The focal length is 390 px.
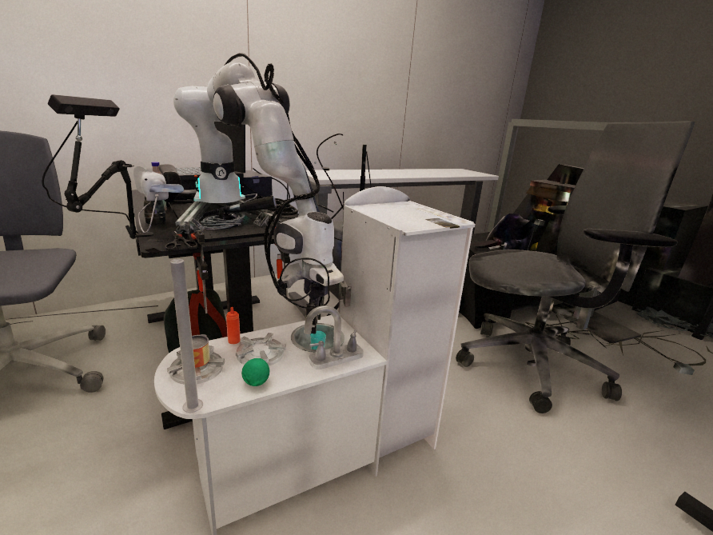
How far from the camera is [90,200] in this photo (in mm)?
1990

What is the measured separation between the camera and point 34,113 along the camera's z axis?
5.743ft

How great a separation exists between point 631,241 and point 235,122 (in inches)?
54.27

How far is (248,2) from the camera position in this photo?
82.52 inches

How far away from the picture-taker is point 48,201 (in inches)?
61.44

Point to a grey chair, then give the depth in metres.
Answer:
(628, 166), 1.562 metres

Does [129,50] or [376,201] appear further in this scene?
[129,50]

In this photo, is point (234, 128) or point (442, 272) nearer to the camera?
point (442, 272)

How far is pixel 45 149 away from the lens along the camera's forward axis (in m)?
1.52

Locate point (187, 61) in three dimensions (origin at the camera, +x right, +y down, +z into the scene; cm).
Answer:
(-90.8, -110.2, 202.6)

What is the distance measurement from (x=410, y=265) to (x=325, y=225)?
0.25m

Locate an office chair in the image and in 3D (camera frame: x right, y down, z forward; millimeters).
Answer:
(6,173), at (-1414, -377, 1508)

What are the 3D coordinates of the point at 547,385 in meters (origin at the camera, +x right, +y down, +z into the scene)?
(0.777, 0.481, 1.600)

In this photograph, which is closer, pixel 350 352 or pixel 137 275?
pixel 350 352

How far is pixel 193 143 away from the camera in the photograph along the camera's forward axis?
2.18 m

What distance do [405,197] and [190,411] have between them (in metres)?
0.89

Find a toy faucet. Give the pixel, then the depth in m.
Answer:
[336,317], 1.031 m

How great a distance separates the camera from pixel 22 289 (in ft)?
4.17

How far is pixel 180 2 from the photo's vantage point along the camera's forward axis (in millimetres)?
1922

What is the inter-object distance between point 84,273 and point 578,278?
2495 millimetres
